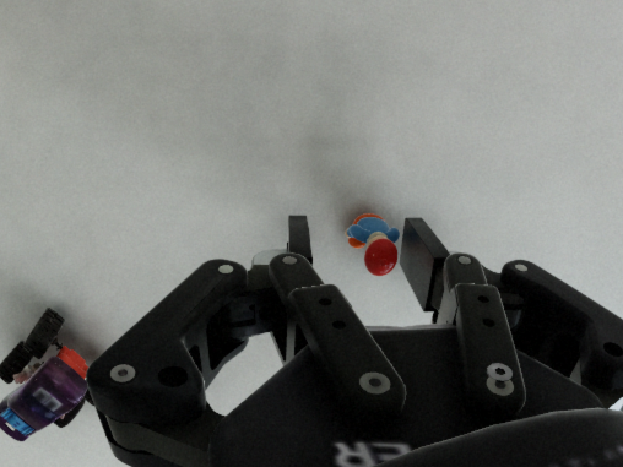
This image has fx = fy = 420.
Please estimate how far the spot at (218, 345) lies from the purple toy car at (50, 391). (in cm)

11.5cm.

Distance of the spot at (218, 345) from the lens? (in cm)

12.0cm.

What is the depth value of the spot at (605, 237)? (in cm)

19.6cm.

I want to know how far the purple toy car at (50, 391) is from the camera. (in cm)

16.5cm.

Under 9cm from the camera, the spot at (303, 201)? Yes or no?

No.

